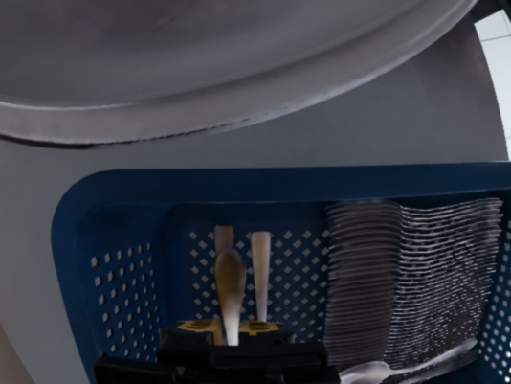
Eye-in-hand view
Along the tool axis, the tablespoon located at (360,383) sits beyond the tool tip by 3.3 centimetres.
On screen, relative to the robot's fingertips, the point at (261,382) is lower.
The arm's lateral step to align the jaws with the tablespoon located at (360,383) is 11.2 centimetres to the right.
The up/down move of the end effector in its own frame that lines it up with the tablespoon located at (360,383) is 8.6 centimetres down.
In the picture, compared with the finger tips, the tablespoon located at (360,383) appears lower.
